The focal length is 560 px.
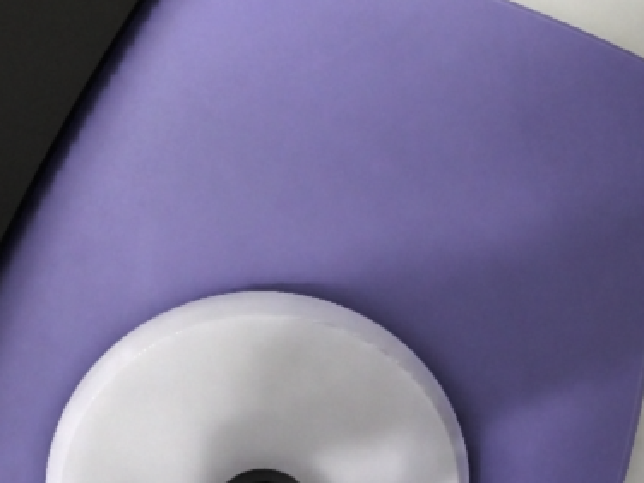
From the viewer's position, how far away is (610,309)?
0.20 meters

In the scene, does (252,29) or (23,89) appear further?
(252,29)

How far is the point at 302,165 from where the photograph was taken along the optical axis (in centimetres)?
19.1

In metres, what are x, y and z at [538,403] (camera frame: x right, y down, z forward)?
(0.078, 0.058, 0.186)

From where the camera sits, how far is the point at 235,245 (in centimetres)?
18.2

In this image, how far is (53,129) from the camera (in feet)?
0.56

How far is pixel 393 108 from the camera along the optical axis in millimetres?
201

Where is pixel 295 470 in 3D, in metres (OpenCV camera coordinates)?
(-0.006, 0.066, 0.153)

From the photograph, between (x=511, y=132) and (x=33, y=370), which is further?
(x=511, y=132)

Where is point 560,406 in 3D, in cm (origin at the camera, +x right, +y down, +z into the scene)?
(8.8, 6.1, 18.7)

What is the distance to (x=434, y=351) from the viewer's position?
0.604 ft

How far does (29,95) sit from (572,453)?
0.23 meters

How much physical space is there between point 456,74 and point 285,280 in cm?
10.4

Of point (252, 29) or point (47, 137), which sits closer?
point (47, 137)

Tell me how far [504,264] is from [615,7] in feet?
0.50

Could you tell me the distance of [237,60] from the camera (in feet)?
0.64

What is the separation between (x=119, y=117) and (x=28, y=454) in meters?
0.12

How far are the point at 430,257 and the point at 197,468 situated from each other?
0.10 metres

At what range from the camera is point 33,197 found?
0.17 meters

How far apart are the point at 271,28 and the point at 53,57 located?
0.272 feet

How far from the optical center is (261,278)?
0.18 metres
